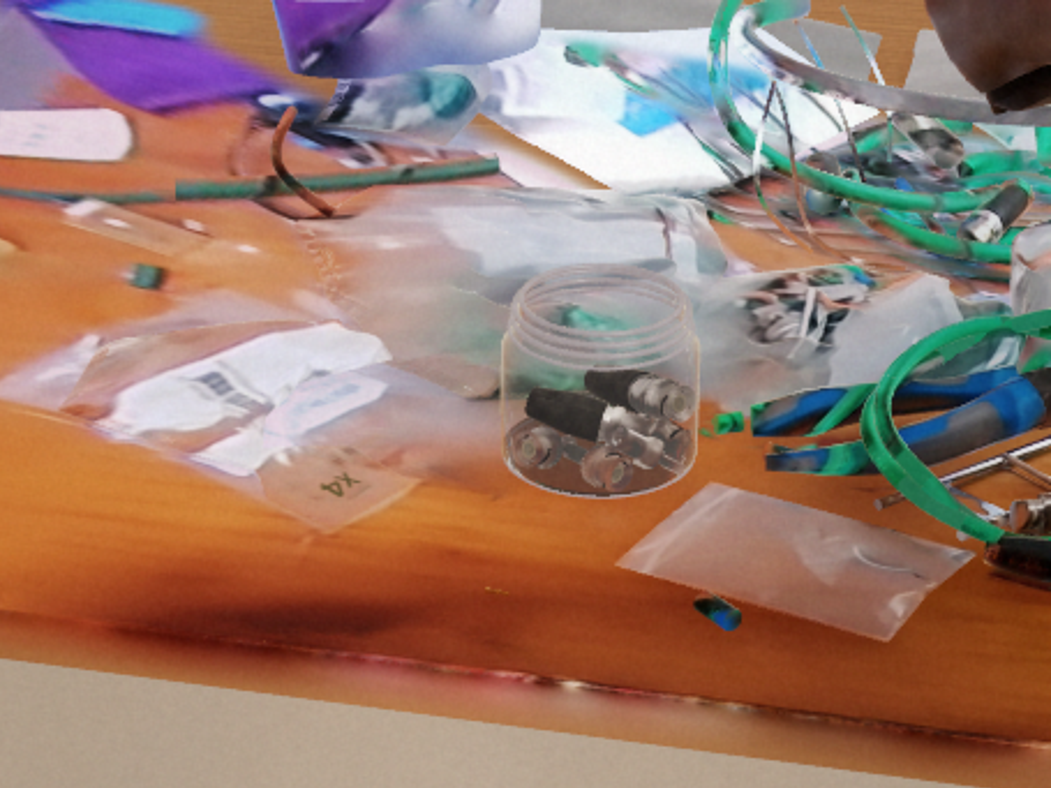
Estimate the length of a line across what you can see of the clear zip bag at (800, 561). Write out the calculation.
True size: about 9.9 cm
Edge pixels: (660, 524), (928, 596)
Apparent size = sqrt((928 - 660)^2 + (596 - 524)^2) = 278 px
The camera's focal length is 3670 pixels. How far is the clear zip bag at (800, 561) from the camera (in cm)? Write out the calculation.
Depth = focal length * true size / apparent size = 3670 * 9.9 / 278 = 130.7 cm
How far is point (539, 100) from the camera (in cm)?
154.8
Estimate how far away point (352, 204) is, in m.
1.491
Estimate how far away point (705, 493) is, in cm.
128.5
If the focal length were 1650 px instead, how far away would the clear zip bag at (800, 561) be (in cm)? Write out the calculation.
Depth = focal length * true size / apparent size = 1650 * 9.9 / 278 = 58.8 cm
